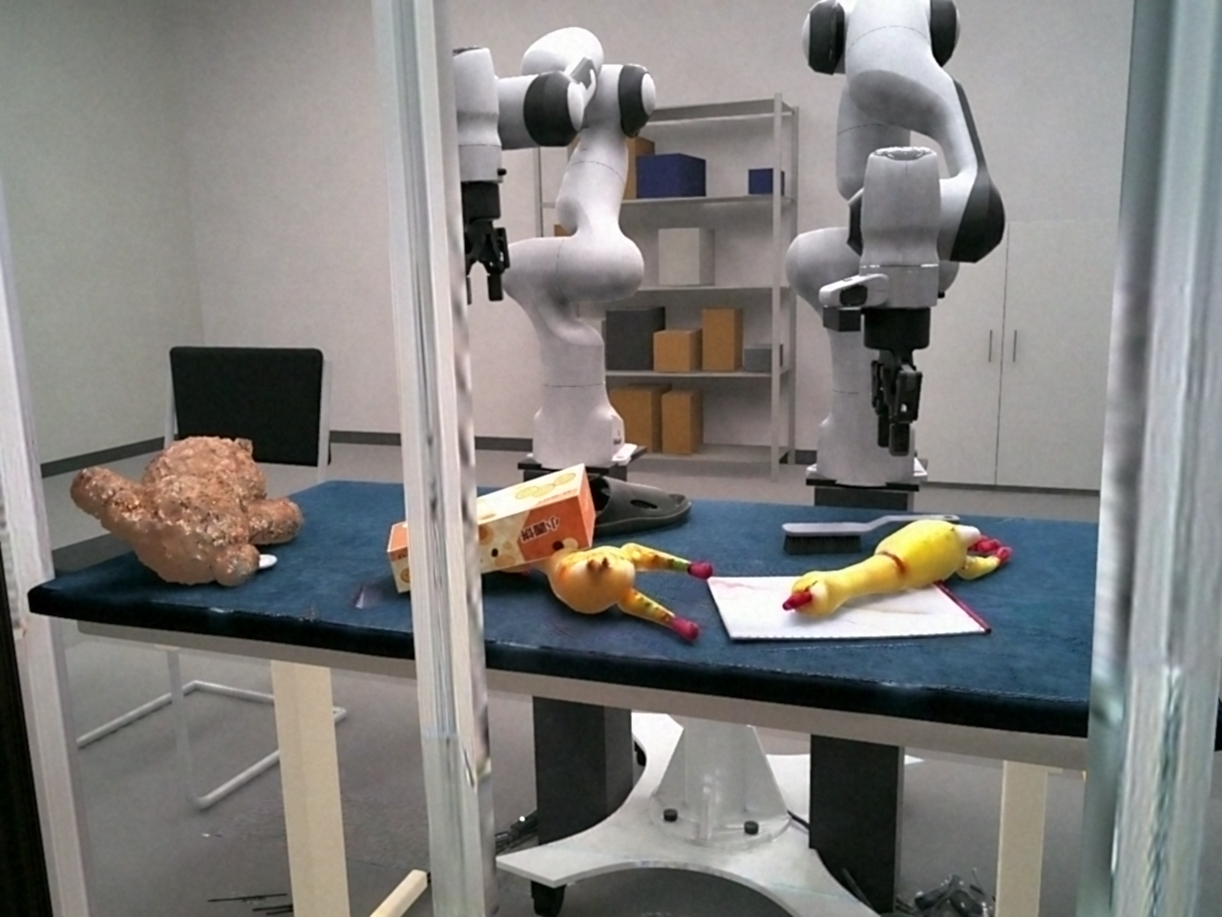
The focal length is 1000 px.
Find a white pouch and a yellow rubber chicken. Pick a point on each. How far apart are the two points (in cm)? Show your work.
White pouch: pixel (758, 619), depth ≈ 97.0 cm
Yellow rubber chicken: pixel (608, 582), depth ≈ 97.7 cm
Gap across the image ≈ 14.9 cm
Depth gap = 97.7 - 97.0 = 0.7 cm
Total distance = √(gap across the image² + depth gap²) = √(14.9² + 0.7²) = 14.9 cm
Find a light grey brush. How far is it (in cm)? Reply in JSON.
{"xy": [813, 535], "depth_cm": 118.5}
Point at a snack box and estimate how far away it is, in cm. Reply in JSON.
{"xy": [535, 530], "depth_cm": 106.6}
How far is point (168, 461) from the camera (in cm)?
122.3
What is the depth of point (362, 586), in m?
1.120
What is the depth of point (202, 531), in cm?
110.9
